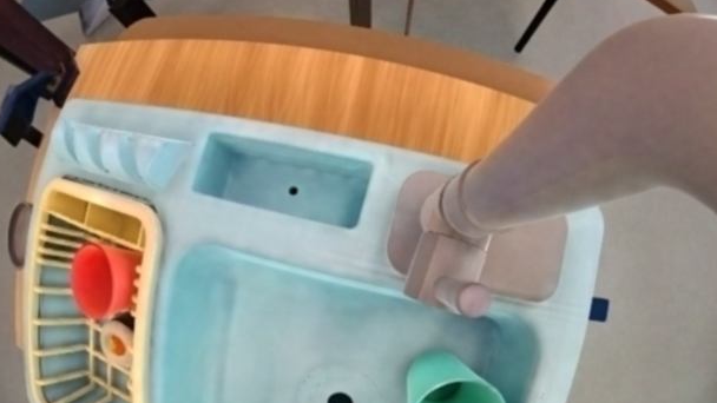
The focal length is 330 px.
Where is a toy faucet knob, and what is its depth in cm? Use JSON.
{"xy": [438, 273], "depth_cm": 10.9}
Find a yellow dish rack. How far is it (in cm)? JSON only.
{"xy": [144, 225], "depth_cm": 14.1}
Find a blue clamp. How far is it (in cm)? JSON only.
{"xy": [59, 93], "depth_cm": 21.5}
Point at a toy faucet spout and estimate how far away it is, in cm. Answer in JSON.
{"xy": [689, 104], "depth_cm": 1.9}
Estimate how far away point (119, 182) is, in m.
0.149
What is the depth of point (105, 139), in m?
0.129
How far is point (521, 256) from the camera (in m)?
0.152
